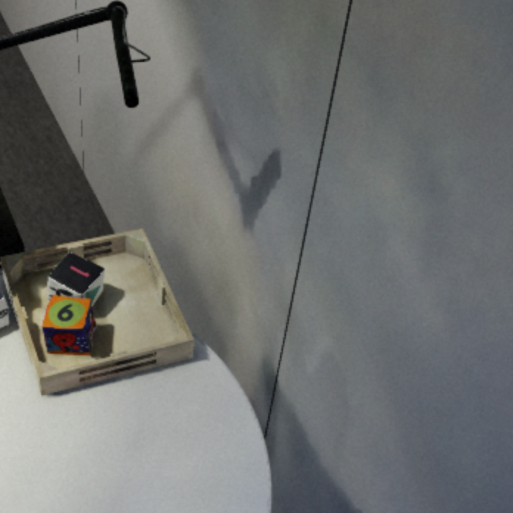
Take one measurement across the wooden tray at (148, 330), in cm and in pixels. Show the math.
True span ≈ 28.4 cm
Opposite edges: (19, 327), (170, 288)
Span in pixels = sqrt((170 - 19)^2 + (327 - 288)^2) = 156 px
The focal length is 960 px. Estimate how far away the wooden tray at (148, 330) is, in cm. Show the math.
Depth = focal length * true span / span in pixels = 960 * 28.4 / 156 = 174.8 cm
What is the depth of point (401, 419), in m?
1.808
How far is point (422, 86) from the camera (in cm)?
144.9
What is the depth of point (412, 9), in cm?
142.0
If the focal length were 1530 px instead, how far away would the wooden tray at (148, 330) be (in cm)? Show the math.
Depth = focal length * true span / span in pixels = 1530 * 28.4 / 156 = 278.5 cm
